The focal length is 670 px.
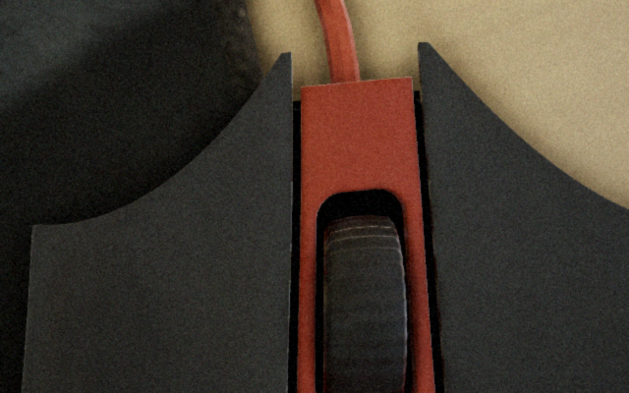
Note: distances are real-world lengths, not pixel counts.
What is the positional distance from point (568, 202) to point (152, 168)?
5.2cm

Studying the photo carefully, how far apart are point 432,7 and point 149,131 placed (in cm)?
4.1

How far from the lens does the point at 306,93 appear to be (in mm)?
68

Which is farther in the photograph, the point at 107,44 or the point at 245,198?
the point at 107,44

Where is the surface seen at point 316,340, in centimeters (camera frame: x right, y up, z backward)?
(0.0, -1.3, -6.2)

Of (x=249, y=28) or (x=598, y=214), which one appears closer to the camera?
(x=598, y=214)

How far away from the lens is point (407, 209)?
63 mm

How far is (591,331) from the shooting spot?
2.39 inches

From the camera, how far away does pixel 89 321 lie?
6.3 cm

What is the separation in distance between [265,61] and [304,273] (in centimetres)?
4.0

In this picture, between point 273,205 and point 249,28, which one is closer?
point 273,205

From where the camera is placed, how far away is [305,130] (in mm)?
66

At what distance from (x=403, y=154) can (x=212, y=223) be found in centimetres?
2.0

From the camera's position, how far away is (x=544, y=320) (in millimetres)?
60

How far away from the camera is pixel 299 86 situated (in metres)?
0.091

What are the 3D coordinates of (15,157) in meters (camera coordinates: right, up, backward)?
(-0.040, 0.005, -0.089)

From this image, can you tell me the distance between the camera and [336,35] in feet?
0.235

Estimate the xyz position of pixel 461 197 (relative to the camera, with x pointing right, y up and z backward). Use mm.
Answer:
(14, 0, -63)

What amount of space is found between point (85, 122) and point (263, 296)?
42 mm

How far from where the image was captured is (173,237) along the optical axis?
64mm
